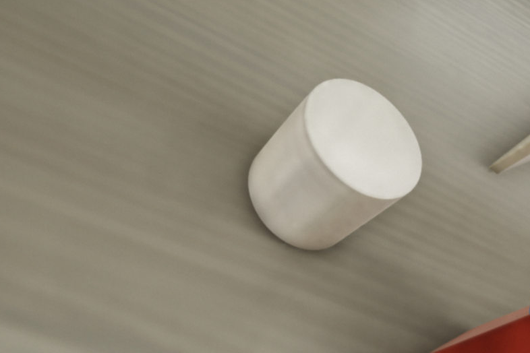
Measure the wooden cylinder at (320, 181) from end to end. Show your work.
True size ≈ 4.0 cm
Opposite edges: (271, 231), (395, 107)
Apparent size = √((395 − 271)² + (231 − 107)²) = 175 px
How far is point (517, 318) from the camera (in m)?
0.12
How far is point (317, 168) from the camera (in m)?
0.12
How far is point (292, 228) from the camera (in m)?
0.14
